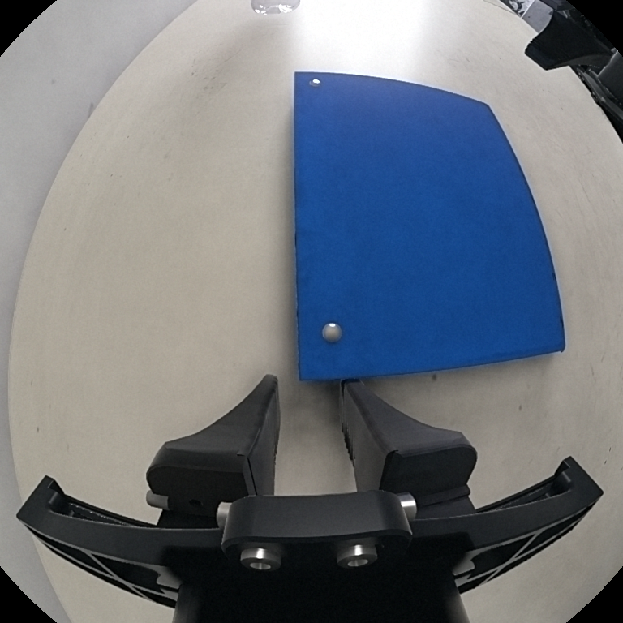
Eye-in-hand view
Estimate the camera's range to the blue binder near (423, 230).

Roughly 0.116 m.

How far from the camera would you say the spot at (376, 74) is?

0.163 m, roughly.

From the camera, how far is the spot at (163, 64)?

Around 0.178 m.

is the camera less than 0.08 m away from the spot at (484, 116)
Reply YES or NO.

NO.

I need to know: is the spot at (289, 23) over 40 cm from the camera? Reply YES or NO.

NO.

